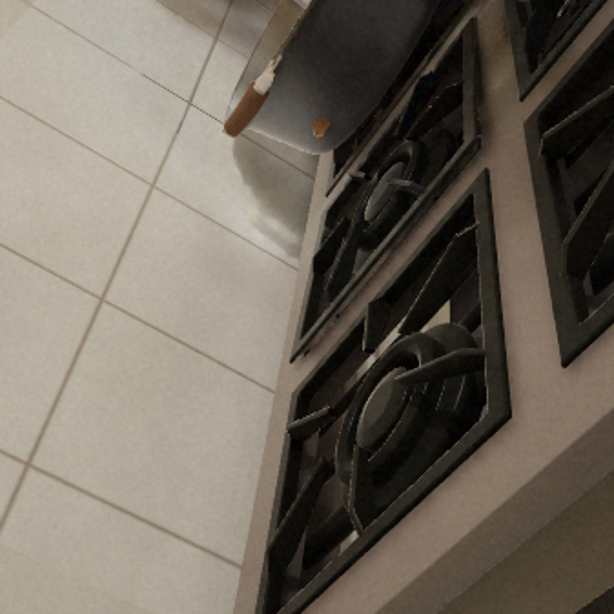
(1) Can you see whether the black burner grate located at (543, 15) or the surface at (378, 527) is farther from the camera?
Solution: the black burner grate located at (543, 15)
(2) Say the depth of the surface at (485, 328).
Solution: 676 millimetres
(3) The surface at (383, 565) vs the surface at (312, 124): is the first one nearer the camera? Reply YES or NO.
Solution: YES
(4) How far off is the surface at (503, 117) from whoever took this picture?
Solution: 871 millimetres
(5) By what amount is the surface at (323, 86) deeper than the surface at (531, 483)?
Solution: 688 millimetres
